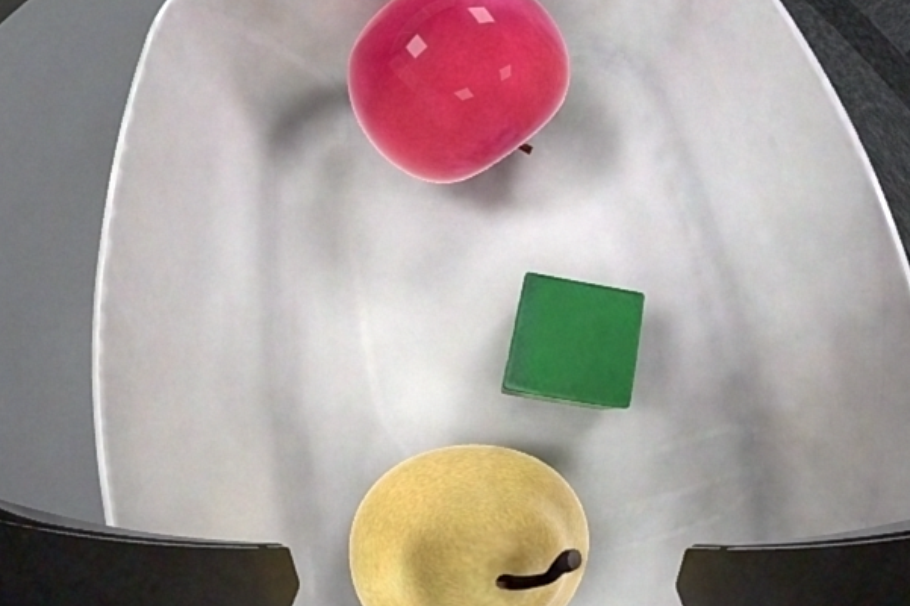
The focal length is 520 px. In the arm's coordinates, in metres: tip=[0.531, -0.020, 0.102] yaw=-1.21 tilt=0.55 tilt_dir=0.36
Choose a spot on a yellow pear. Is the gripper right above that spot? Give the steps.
Yellow pear: at (477, 565)
Spot straight below the gripper: (487, 559)
Offset right in the image: about -0.002 m
Offset up in the image: about -0.002 m
Image right, in the arm's axes = (cos(yaw), sin(yaw)) = (cos(-1.21), sin(-1.21)) = (0.353, -0.936)
Image up, in the arm's axes = (-sin(yaw), cos(yaw)) = (0.936, 0.353)
Move = offset right * image right + offset up * image up = -0.002 * (0.353, -0.936) + (-0.002) * (0.936, 0.353) = (-0.003, 0.001) m
New position = tip + move = (0.531, -0.020) + (-0.003, 0.001) = (0.528, -0.019) m
Length of the move = sqrt((-0.003)^2 + 0.001^2) = 0.003 m
Lined up (within 0.02 m)? 0.003 < 0.02, so yes
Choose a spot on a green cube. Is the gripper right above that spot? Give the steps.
Green cube: at (559, 318)
Spot straight below the gripper: (487, 559)
Offset right in the image: about 0.021 m
Offset up in the image: about 0.062 m
Image right, in the arm's axes = (cos(yaw), sin(yaw)) = (cos(-1.21), sin(-1.21)) = (0.353, -0.936)
Image up, in the arm's axes = (-sin(yaw), cos(yaw)) = (0.936, 0.353)
Move = offset right * image right + offset up * image up = 0.021 * (0.353, -0.936) + 0.062 * (0.936, 0.353) = (0.065, 0.002) m
New position = tip + move = (0.531, -0.020) + (0.065, 0.002) = (0.596, -0.018) m
Length of the move = sqrt(0.065^2 + 0.002^2) = 0.065 m
Lined up (within 0.02 m)? 0.065 >= 0.02, so no
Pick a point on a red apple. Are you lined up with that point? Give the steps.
Red apple: at (486, 73)
Spot straight below the gripper: (487, 559)
Offset right in the image: about 0.000 m
Offset up in the image: about 0.129 m
Image right, in the arm's axes = (cos(yaw), sin(yaw)) = (cos(-1.21), sin(-1.21)) = (0.353, -0.936)
Image up, in the arm's axes = (-sin(yaw), cos(yaw)) = (0.936, 0.353)
Move = offset right * image right + offset up * image up = 0.000 * (0.353, -0.936) + 0.129 * (0.936, 0.353) = (0.121, 0.046) m
New position = tip + move = (0.531, -0.020) + (0.121, 0.046) = (0.652, 0.026) m
Length of the move = sqrt(0.121^2 + 0.046^2) = 0.129 m
Lined up (within 0.02 m)? 0.129 >= 0.02, so no
